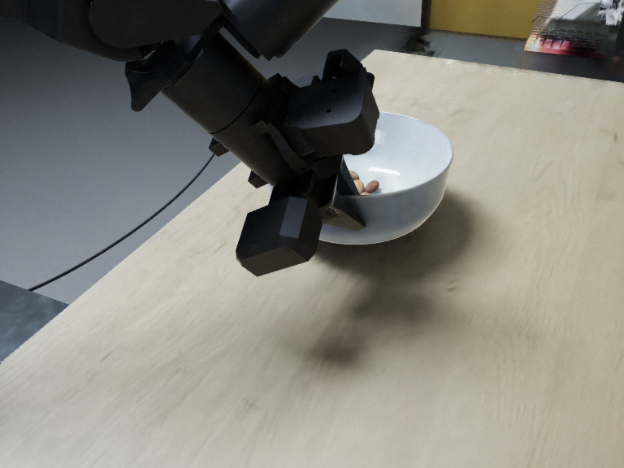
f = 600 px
### Which is closer: the point at (513, 287), the point at (395, 114)?
The point at (513, 287).

### I want to know how far the point at (574, 248) is from the camera.
I'd estimate 56.5 centimeters.

### Say the depth of the point at (348, 451).
Depth: 40.0 centimeters.

### what is distance of the point at (329, 362) to the camera
That's 46.2 centimeters.

### Please tell me the depth of the point at (91, 329) as seen from the camera.
50.1 centimeters or so.

### How far from the camera would you say the point at (250, 326) is?
49.8 centimeters from the camera.

### Distance from the point at (348, 451) to the point at (329, 362)?
Roughly 7.8 centimeters.

### Work out how far the point at (91, 329) is from the point at (395, 114).
Just about 36.0 centimeters.

